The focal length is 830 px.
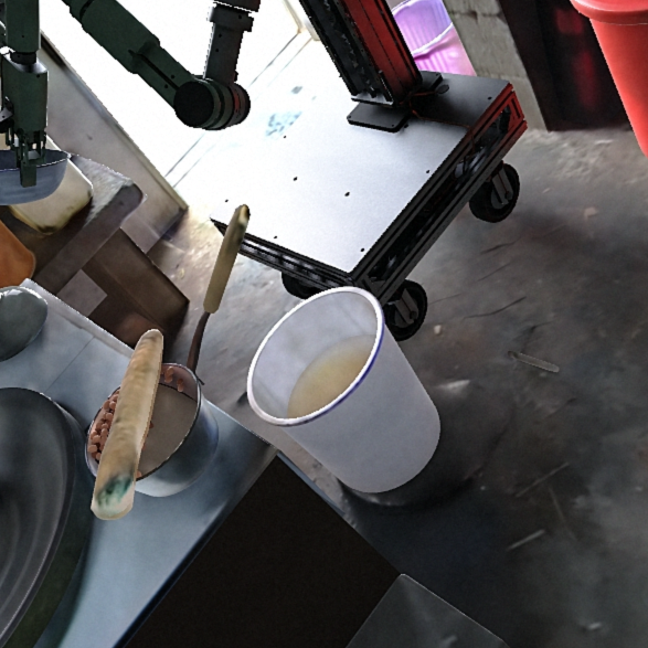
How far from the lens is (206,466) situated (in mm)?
998

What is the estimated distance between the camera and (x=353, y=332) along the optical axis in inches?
70.76

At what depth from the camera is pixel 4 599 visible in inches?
41.44

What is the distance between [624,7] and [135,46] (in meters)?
0.965

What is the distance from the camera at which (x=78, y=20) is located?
1156 mm

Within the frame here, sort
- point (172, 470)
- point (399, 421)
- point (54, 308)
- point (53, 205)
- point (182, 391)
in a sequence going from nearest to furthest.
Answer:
point (172, 470)
point (182, 391)
point (54, 308)
point (399, 421)
point (53, 205)

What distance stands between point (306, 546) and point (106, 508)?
0.936 ft

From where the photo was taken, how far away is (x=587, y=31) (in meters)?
1.954

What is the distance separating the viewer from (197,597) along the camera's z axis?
3.147 ft

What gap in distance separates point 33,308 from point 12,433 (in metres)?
0.235

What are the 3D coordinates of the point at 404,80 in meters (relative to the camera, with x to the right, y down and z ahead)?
(0.187, -0.565, 1.914)

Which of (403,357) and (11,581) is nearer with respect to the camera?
(11,581)

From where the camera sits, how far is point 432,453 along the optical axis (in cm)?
176.5

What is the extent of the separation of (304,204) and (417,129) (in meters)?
0.306

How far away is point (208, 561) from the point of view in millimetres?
953

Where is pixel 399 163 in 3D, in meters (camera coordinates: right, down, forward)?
(0.165, -0.351, 1.815)

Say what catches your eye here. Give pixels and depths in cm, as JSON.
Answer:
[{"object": "wooden stick", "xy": [136, 429], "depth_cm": 94.2}, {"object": "white plastic bucket", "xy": [332, 406], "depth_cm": 151.5}]
